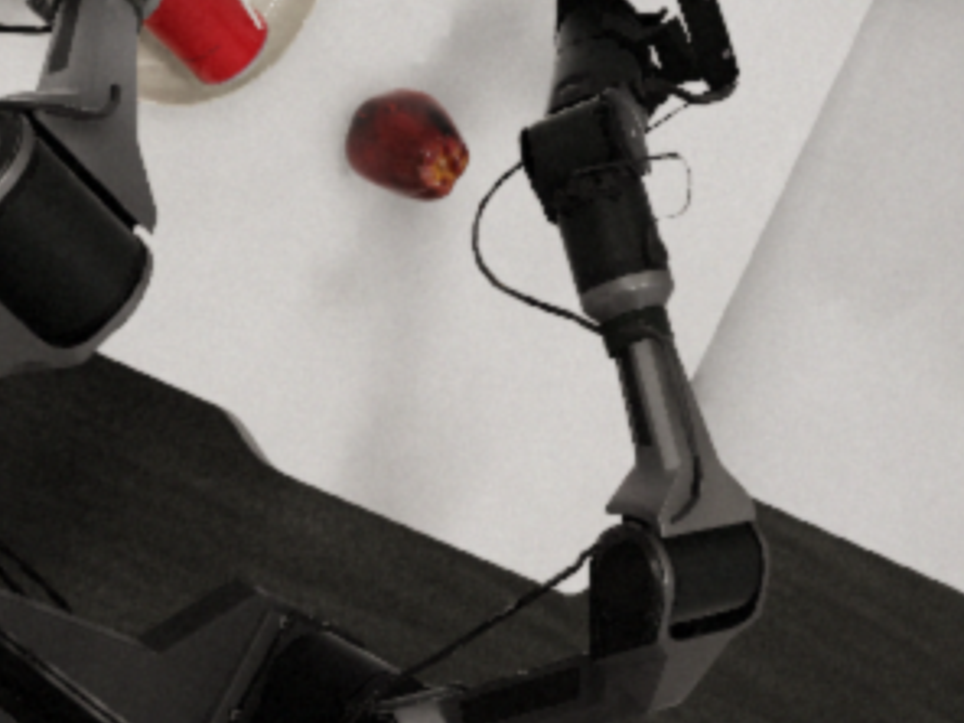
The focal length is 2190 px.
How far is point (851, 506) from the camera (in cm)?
169.6
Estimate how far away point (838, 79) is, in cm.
183.4
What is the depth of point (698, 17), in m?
1.36
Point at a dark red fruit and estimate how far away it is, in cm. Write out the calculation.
Location: (382, 144)
Endpoints: (351, 114), (465, 171)
Apparent size = √((465 − 351)² + (171 − 114)²) = 127 px
True size ≈ 8.7 cm
Depth = focal length × true size ÷ apparent size = 2190 × 8.7 ÷ 127 = 150.0 cm
